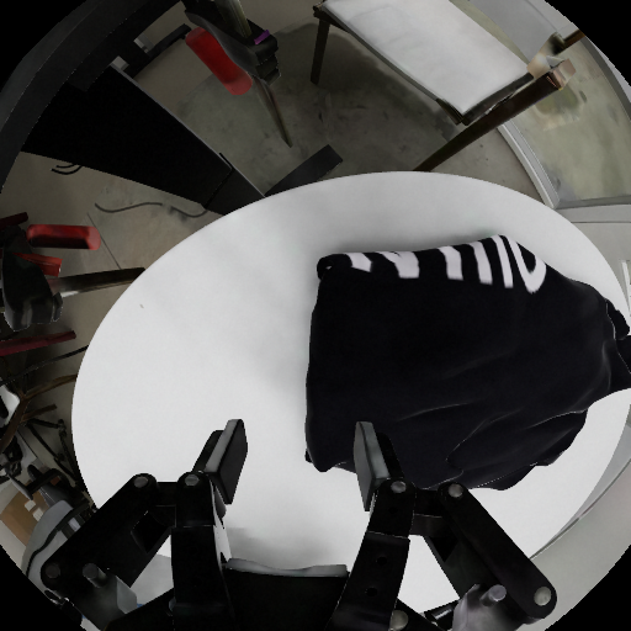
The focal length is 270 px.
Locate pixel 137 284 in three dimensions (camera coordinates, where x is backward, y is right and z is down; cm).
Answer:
(-16.3, -12.8, -2.3)

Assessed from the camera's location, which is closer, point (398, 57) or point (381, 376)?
point (381, 376)

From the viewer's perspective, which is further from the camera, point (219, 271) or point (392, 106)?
point (392, 106)

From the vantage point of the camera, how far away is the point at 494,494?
212mm

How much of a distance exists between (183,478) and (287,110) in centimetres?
99.7

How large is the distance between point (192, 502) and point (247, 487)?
17.3 cm

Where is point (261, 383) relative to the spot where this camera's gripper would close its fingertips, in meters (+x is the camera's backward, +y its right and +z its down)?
(-0.057, -0.029, -0.009)

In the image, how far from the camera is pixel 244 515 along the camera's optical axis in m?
0.214

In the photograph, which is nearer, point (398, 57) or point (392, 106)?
point (398, 57)

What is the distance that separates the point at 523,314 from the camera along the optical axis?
0.138m

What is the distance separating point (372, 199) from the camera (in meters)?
0.150

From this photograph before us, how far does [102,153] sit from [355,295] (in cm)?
23.1

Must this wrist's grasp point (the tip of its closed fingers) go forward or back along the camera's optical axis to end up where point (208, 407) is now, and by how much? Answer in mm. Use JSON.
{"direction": "forward", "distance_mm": 63}

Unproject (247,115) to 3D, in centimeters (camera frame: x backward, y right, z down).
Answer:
(-72.6, -23.6, -69.1)

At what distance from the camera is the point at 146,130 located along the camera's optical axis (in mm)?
167

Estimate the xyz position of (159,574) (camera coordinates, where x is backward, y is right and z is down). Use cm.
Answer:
(-14.2, -15.4, 25.6)

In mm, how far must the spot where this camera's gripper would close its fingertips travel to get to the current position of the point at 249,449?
98

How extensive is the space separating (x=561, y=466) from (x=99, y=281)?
0.566 metres

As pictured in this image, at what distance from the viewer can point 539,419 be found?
0.152m

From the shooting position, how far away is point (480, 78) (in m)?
0.350

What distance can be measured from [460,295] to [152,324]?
0.200 meters

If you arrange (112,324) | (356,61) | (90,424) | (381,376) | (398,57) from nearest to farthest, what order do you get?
(381,376)
(112,324)
(90,424)
(398,57)
(356,61)

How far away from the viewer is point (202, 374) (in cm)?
17.7

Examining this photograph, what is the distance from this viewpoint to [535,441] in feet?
0.521

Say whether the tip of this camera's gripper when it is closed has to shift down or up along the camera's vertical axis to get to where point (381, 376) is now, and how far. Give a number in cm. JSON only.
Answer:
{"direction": "up", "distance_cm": 2.2}

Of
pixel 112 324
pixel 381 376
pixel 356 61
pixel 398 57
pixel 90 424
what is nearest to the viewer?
pixel 381 376

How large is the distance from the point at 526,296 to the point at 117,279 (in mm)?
327
